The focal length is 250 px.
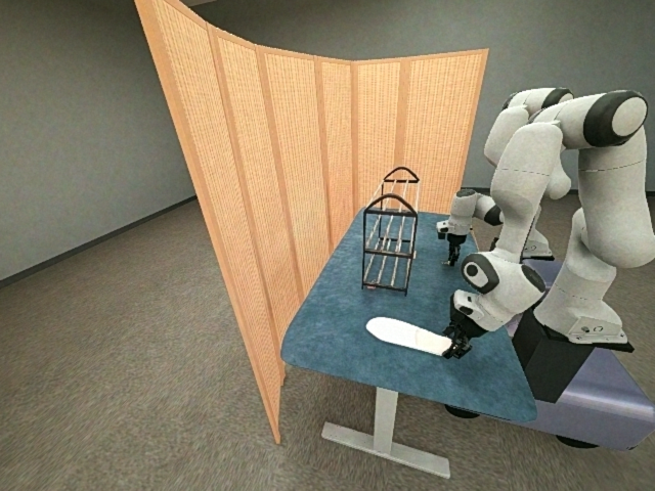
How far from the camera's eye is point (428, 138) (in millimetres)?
1835

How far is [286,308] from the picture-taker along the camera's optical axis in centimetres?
152.7

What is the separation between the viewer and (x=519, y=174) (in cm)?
56.0

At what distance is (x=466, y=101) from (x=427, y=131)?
0.288 metres

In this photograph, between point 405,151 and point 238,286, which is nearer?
point 238,286

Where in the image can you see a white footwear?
(384,327)

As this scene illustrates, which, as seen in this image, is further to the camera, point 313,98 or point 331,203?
point 331,203

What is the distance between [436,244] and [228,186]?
1.068 m

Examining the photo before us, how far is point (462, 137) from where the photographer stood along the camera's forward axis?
179.4 centimetres

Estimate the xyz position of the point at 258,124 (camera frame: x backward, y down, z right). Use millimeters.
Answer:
(-1090, -537, -306)

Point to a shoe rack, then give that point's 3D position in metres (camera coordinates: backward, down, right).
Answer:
(396,254), at (-0.918, 0.032, 0.258)

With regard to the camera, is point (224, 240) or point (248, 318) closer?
point (224, 240)

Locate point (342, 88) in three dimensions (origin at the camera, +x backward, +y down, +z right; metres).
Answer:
(-1.610, -1.028, 0.097)

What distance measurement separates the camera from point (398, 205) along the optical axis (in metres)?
2.121

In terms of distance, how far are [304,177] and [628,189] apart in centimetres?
129.7

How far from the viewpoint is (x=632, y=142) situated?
21.41 inches

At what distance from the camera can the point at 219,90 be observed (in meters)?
0.812

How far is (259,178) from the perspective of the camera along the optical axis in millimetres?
1123

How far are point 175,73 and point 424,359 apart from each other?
39.12 inches
